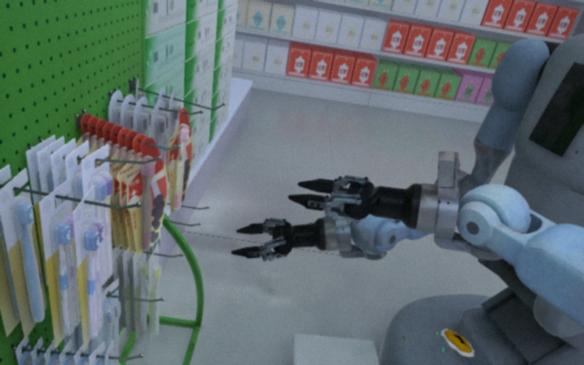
<question>Does the gap between the lens and the surface at x=326, y=183 exceed 37 cm?</question>
<answer>Yep</answer>
<question>Relative to the camera, is the surface at x=577, y=311 farther off than the surface at x=125, y=43?</question>
<answer>Nope</answer>
<question>Checking: how far is the surface at x=225, y=320 from my camera right now?</question>
<answer>The surface at x=225, y=320 is at a depth of 135.7 cm.</answer>
<question>Give me the range from the camera to the surface at x=193, y=223.</question>
<answer>Measured from the camera, the surface at x=193, y=223 is 180.4 cm away.</answer>
<question>Any idea how far the surface at x=225, y=320 is from the surface at x=125, y=43?</question>
<answer>The distance of the surface at x=225, y=320 from the surface at x=125, y=43 is about 91.7 cm.</answer>
